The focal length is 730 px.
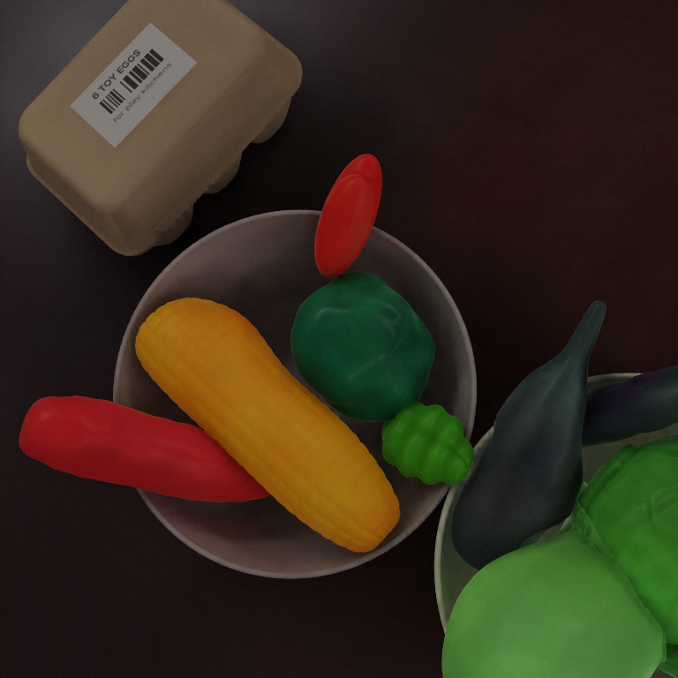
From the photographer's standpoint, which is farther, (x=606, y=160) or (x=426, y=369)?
(x=606, y=160)

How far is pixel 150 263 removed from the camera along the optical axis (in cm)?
42.6

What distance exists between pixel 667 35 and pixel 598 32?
38 millimetres

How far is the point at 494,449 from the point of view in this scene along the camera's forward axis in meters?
0.306

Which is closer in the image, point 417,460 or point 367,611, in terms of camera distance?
point 417,460

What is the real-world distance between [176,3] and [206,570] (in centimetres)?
29.8

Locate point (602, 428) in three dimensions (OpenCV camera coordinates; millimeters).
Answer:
(110, 37, 303)

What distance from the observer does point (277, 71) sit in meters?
0.376

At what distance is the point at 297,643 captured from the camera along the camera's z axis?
379mm

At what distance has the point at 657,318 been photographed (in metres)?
0.383

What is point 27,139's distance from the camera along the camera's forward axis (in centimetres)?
36.9

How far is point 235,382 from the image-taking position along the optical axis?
0.323 metres

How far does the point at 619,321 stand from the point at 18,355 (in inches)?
13.41

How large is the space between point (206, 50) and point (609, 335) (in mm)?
255

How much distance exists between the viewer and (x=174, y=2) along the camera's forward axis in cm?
37.1

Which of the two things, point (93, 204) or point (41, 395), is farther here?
point (41, 395)

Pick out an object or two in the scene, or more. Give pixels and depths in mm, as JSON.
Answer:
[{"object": "beige box-shaped container", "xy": [186, 63], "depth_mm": 364}, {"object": "toy eggplant", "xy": [545, 450], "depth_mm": 294}, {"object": "green toy pepper", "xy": [366, 377], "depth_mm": 321}, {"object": "yellow toy food", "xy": [232, 368], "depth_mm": 325}, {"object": "red oval toy", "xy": [356, 218], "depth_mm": 314}, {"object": "bumpy green toy vegetable", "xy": [425, 448], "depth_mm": 318}]

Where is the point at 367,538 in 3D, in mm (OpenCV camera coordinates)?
(12, 85, 309)
